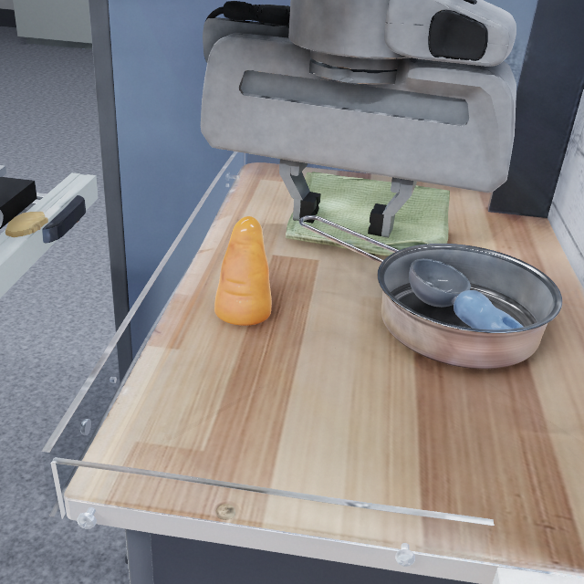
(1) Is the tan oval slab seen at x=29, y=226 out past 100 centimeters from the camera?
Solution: nope
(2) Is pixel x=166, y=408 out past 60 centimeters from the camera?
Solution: nope
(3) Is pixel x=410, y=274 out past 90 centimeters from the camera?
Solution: nope
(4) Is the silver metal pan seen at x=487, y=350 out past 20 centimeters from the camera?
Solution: yep
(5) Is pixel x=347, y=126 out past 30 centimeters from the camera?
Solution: yep
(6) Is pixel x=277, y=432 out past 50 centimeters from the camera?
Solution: nope
